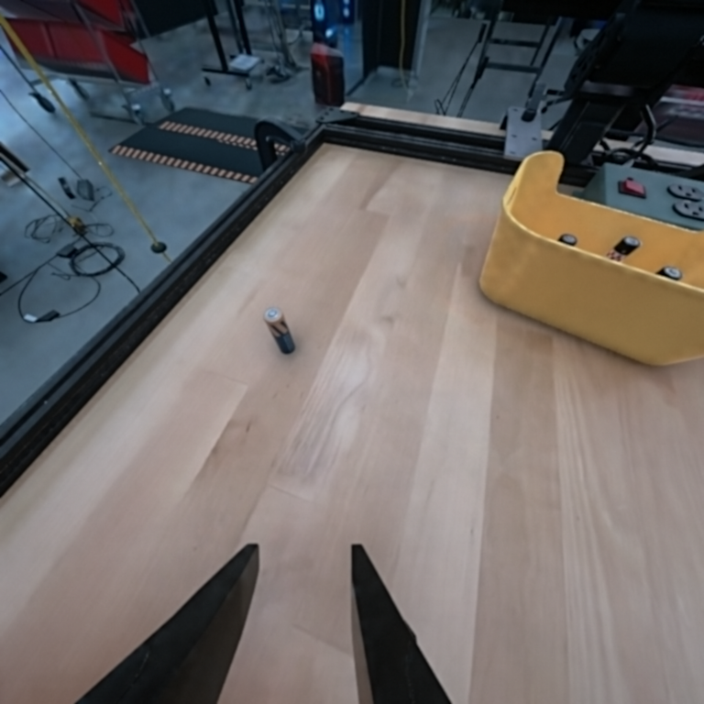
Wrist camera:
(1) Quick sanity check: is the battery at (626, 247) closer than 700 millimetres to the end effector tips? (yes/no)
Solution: Yes
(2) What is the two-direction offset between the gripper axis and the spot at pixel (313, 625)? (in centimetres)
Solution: Left: 0.4 centimetres and down: 7.8 centimetres
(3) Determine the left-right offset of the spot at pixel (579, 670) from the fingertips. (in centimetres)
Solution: Right: 13.4 centimetres
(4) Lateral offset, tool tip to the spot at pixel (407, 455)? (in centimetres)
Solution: Right: 5.7 centimetres
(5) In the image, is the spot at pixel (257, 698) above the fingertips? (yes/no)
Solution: No
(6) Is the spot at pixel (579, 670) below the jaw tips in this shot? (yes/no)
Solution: Yes
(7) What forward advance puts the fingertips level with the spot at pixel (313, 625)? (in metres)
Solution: 0.040 metres
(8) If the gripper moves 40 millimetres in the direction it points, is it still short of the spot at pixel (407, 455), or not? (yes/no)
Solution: Yes
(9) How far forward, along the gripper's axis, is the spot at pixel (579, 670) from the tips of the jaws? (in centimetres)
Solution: 3.2 centimetres
